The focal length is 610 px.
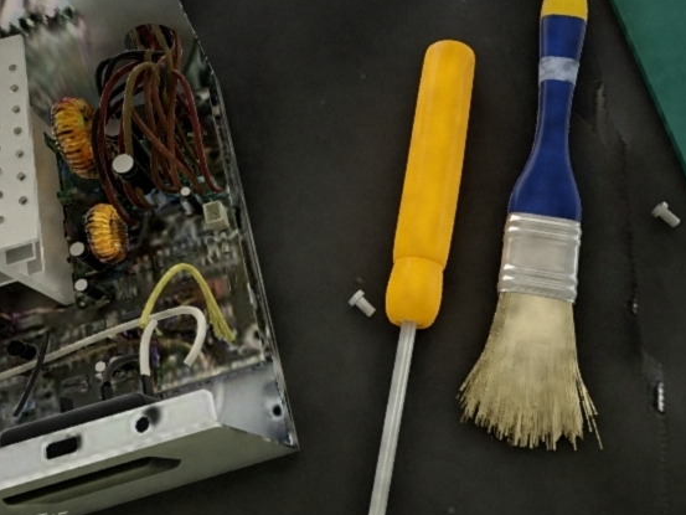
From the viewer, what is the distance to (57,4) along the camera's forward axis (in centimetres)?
18.7

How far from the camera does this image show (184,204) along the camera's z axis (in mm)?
205

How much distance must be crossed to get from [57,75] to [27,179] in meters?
0.064

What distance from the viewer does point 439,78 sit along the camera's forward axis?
0.207 m

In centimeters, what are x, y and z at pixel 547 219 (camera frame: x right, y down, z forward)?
(6.6, -1.2, 19.4)

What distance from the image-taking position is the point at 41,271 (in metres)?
0.179

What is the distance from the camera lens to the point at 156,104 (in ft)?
0.642

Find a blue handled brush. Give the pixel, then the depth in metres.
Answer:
(532, 344), 0.181 metres

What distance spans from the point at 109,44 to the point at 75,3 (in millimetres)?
19

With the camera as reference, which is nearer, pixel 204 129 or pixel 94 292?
pixel 94 292

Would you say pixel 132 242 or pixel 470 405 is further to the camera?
pixel 132 242

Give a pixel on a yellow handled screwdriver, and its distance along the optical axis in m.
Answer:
(444,99), 0.204 m

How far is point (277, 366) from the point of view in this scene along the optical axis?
189 mm

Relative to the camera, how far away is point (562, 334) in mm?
181

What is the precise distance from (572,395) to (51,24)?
0.638 feet

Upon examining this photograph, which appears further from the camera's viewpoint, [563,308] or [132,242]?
[132,242]

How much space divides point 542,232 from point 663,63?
0.287ft

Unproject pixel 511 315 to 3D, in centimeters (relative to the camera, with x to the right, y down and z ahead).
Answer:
(5.2, 1.8, 18.4)

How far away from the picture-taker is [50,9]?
0.188m
